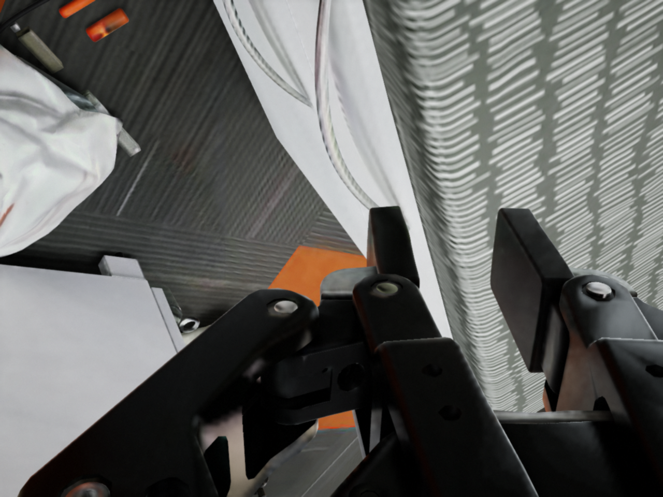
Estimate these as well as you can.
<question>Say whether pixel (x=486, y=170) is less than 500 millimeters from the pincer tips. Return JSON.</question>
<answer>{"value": true}</answer>
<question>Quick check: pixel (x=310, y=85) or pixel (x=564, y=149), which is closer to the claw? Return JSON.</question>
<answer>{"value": "pixel (x=564, y=149)"}</answer>
